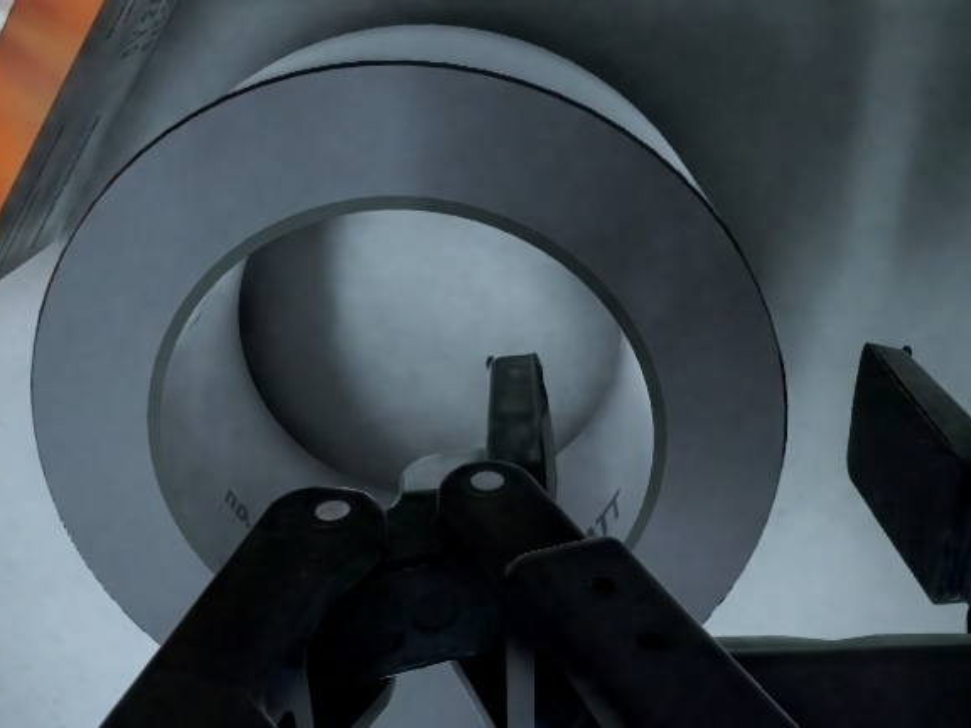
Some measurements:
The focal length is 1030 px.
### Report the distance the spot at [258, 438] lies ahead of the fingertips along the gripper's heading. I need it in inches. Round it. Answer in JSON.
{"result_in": 1}

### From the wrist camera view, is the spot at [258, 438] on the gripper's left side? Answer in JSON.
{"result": true}

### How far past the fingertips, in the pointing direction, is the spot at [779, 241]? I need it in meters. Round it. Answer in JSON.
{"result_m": 0.03}

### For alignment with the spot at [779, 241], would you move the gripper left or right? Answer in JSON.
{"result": "right"}

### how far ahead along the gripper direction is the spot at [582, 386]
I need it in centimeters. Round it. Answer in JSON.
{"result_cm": 4}

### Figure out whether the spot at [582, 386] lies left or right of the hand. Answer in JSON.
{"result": "left"}

